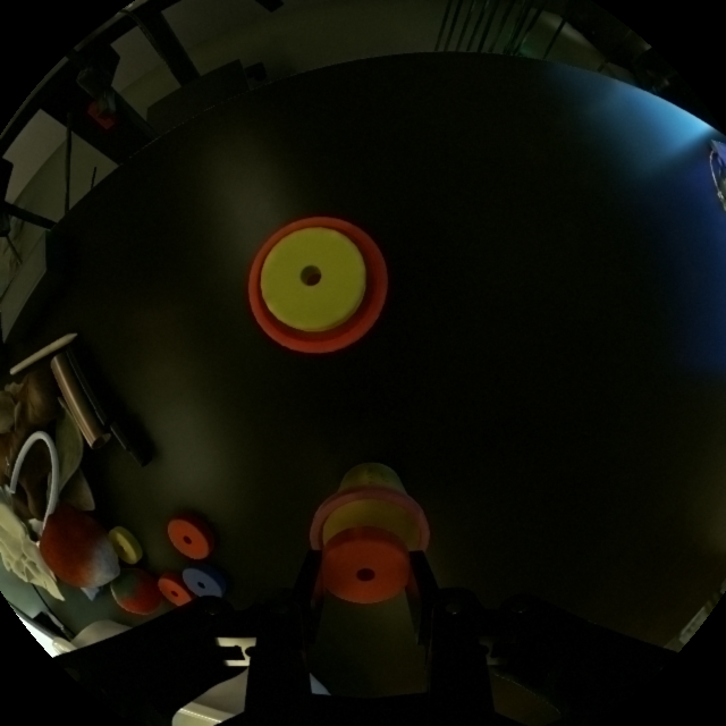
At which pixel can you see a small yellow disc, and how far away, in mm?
(332, 245), 95 mm

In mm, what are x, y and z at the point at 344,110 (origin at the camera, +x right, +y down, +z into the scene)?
(-14, -185, 161)

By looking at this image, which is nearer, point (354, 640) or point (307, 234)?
point (307, 234)

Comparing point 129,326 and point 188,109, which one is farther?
point 188,109

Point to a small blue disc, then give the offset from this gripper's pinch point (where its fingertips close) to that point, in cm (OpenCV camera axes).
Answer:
[211, 584], offset (-11.9, 8.5, 5.9)

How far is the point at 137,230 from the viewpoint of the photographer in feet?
0.54

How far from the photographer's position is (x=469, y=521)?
170mm

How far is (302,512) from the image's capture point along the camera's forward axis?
0.17 m

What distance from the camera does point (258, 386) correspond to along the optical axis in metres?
0.17

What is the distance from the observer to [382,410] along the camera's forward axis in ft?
0.55

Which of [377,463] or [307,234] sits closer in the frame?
[307,234]

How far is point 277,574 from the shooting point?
173mm

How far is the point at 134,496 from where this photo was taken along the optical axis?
0.17m

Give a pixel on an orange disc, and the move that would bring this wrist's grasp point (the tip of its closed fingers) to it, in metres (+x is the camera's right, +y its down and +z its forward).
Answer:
[376, 577], offset (0.004, -0.003, -0.009)

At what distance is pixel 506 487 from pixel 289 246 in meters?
0.19

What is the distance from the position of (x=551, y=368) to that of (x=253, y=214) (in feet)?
0.71

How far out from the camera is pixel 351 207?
16.4cm

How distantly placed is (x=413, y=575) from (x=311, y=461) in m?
0.10

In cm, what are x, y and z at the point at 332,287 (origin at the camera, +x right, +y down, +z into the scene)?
(-1.0, -2.5, 9.5)

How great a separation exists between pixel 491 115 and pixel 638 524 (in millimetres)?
397
